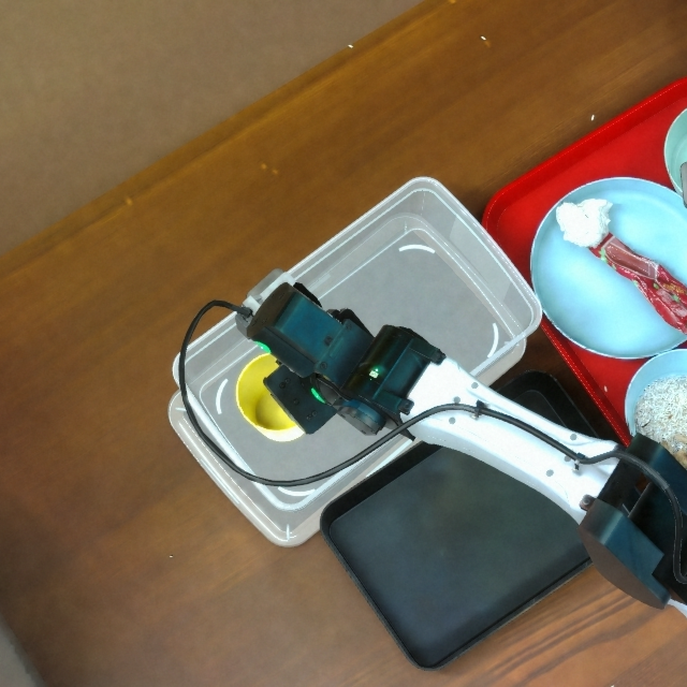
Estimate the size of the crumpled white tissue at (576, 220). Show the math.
Real size ≈ 4.9 cm
Endpoints: (557, 219), (607, 224)
Size in the image = √((607 − 557)² + (224 − 219)²) = 50 px
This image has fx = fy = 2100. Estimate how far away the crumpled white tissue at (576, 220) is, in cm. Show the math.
Distance = focal length × real size / size in the image = 2100 × 4.9 / 50 = 205.8 cm
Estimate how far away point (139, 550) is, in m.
1.994
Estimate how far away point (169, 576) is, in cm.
198.7
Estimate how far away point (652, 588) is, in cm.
160.9
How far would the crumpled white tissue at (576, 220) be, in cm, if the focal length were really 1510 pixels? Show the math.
Distance = focal length × real size / size in the image = 1510 × 4.9 / 50 = 148.0 cm
